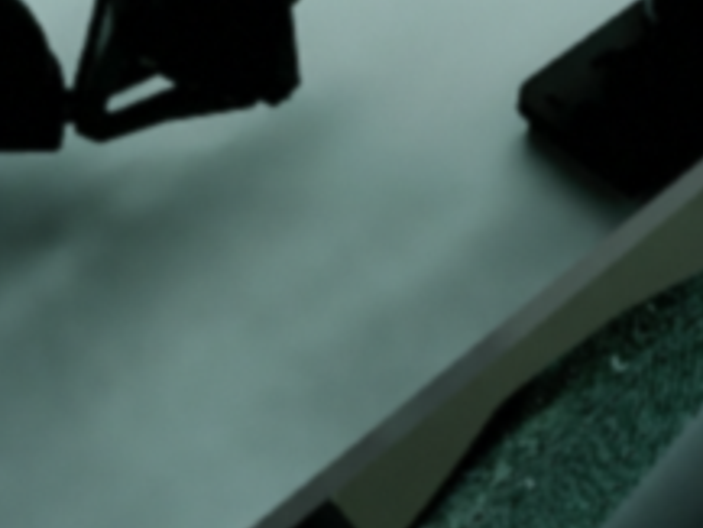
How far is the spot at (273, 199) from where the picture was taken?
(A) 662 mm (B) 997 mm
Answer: A
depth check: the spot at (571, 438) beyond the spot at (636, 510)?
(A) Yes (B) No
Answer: A
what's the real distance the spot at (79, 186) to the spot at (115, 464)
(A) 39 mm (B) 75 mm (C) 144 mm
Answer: C
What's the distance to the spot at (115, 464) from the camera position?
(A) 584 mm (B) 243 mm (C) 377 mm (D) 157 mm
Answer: A
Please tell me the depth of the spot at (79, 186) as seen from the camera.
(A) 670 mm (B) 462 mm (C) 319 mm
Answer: A
